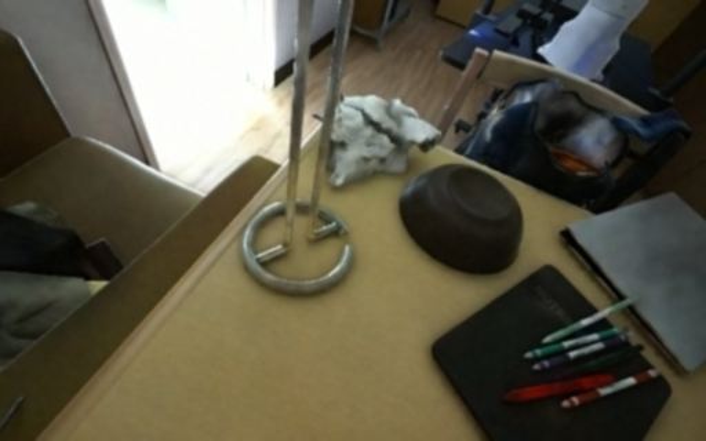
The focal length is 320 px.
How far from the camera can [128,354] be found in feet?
0.965

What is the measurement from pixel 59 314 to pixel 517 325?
0.661 metres

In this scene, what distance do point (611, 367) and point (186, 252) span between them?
584 millimetres

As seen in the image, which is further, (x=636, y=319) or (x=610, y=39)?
(x=610, y=39)

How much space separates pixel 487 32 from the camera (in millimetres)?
1047

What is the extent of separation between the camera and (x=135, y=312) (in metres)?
0.411

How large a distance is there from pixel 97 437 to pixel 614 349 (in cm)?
55.6

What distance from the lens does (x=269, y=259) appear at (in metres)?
0.384

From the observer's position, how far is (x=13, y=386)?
0.334 metres

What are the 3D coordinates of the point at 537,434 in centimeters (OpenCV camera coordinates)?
(18.5, 21.5, 31.7)

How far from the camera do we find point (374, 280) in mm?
398

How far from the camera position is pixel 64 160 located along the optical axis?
30.33 inches

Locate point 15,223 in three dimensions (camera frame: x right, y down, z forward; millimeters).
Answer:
(-605, 6, 568)

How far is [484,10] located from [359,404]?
4.336 ft

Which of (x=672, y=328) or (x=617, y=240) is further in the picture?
(x=617, y=240)

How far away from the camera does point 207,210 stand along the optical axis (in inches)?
20.59

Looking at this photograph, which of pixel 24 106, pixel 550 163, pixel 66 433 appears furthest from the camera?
pixel 24 106

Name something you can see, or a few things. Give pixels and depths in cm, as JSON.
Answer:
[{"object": "white towel", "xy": [375, 134], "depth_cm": 50.0}, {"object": "dark pen", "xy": [607, 359], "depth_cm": 37.9}, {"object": "bowl", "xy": [481, 239], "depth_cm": 41.4}, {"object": "bag", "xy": [581, 145], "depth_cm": 65.7}, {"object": "red white writing utensil", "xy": [651, 372], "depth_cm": 38.3}, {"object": "steel paper towel holder", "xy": [301, 87], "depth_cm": 22.5}]
